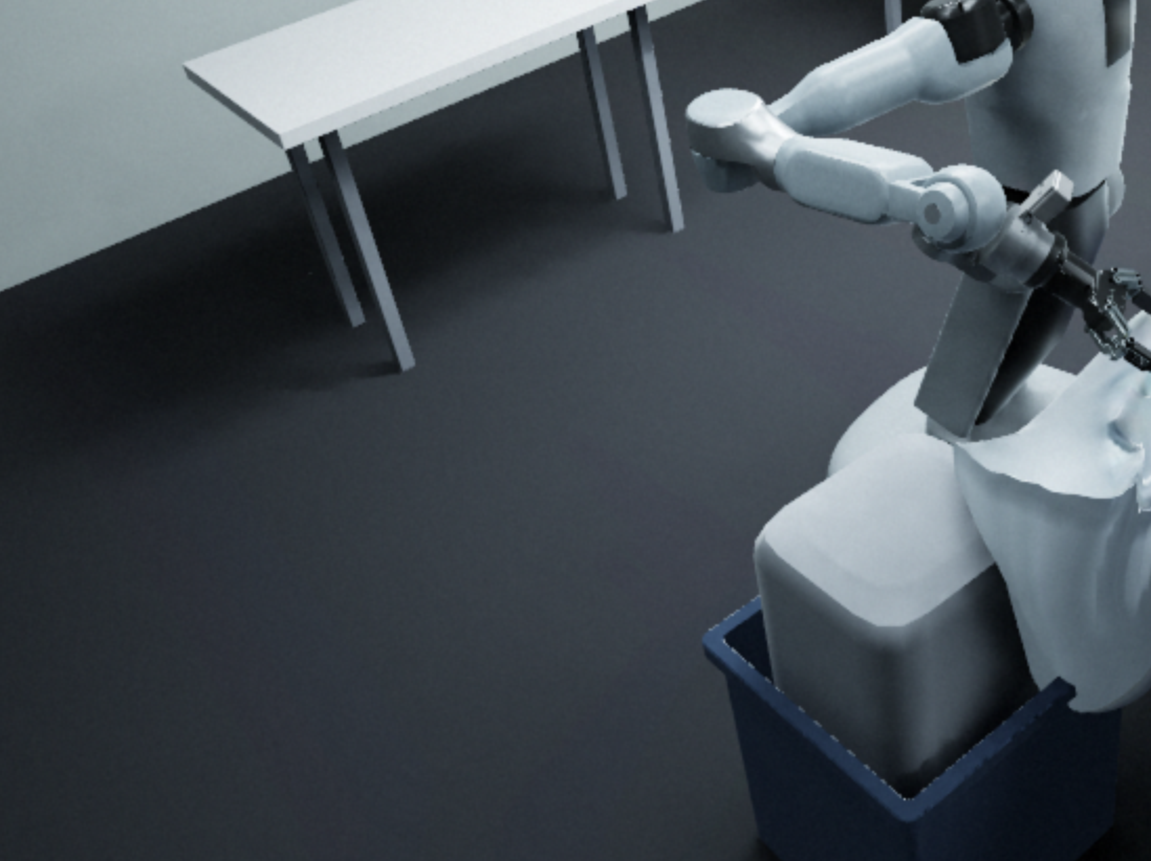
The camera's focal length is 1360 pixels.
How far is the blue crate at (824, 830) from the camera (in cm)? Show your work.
Physical size ≈ 54.1 cm
Edge pixels: (742, 756), (1087, 848)
Size in the image = √((1087 − 742)² + (848 − 756)²) = 357 px
Distance = focal length × physical size / size in the image = 1360 × 54.1 / 357 = 206.1 cm
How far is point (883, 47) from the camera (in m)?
1.725
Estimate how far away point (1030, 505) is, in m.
1.556
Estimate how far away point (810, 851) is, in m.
2.004
